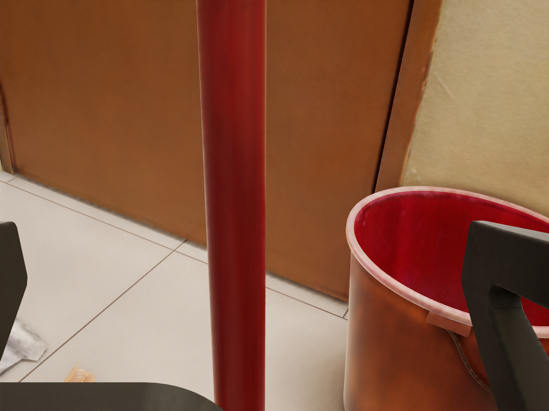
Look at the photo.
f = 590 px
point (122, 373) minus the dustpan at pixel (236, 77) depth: 734 mm.
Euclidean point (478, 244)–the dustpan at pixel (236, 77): 78 mm.
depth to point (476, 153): 819 mm.
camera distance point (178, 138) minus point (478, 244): 957 mm.
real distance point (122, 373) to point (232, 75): 820 mm.
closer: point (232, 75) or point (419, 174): Point (232, 75).
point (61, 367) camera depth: 891 mm.
